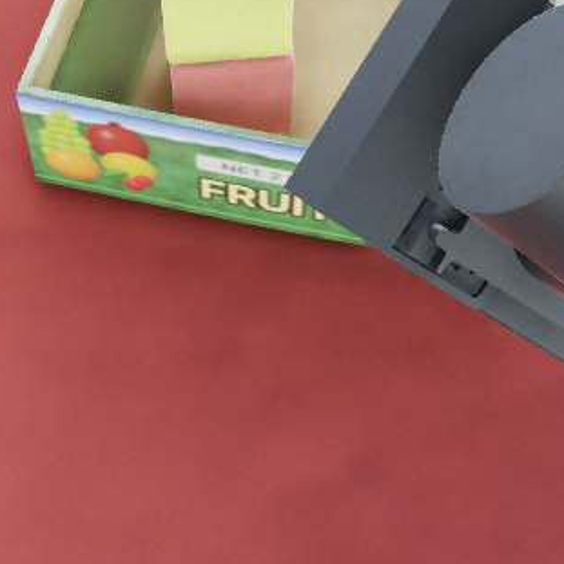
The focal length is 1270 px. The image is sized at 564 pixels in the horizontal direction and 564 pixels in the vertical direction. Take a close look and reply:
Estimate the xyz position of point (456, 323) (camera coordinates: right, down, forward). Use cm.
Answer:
(8.3, 2.0, 61.3)

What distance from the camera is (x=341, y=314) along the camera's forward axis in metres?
0.61

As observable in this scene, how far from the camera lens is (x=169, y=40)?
58.6 cm

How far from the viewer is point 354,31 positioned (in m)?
0.69

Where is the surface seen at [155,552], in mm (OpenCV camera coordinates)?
(-54, 115, 553)

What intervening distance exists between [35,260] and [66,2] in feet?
0.42

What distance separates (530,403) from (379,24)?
0.762 feet

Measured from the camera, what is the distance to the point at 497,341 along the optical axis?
23.96 inches

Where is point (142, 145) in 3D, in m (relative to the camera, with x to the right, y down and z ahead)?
(-0.066, -0.064, 0.595)

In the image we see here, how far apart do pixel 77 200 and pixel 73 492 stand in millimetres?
154

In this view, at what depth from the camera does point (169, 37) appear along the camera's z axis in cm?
58.4

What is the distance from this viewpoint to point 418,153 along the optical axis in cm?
33.6

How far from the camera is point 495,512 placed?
56.7cm

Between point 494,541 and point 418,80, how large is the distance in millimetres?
290

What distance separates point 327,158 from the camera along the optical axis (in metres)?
0.34

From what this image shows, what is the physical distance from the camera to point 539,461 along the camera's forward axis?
0.58 m
